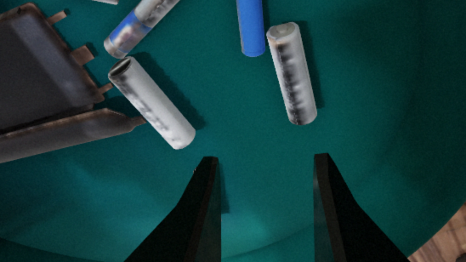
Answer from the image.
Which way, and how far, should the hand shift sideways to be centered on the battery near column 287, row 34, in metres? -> right by 0.008 m
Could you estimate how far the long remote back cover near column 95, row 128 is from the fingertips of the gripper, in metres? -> around 0.114 m
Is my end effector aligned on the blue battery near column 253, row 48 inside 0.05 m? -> yes
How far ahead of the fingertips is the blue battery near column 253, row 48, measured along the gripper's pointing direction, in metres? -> around 0.073 m
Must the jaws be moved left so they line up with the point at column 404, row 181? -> no
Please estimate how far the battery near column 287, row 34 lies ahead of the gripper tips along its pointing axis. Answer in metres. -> around 0.071 m
